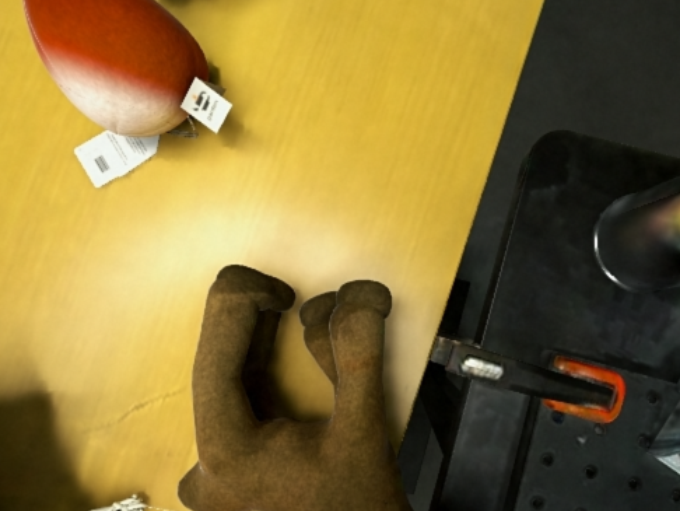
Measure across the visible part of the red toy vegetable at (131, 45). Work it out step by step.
True size ≈ 7.5 cm
Edges: (54, 82), (180, 23)
Size in the image = √((180 - 54)² + (82 - 23)²) = 139 px
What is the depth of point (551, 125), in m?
0.952
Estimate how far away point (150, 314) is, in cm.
21.0
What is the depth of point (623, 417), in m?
0.184
